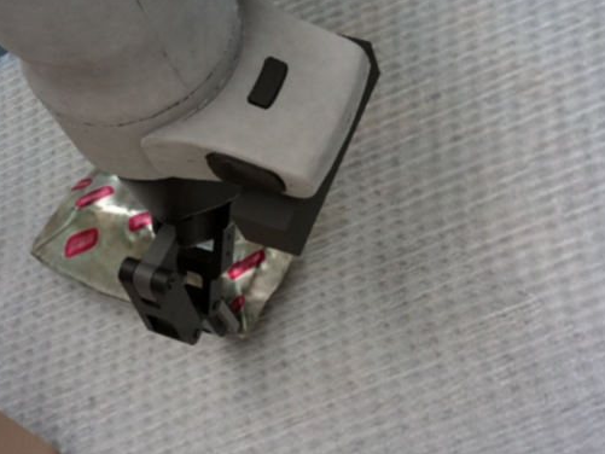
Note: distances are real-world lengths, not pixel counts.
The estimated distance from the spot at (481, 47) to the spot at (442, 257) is 13.0 cm.
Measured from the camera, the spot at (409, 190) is 69.6 cm away.
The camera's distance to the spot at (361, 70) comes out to 51.0 cm.
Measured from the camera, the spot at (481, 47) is 72.2 cm away.
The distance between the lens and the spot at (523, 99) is 69.6 cm.
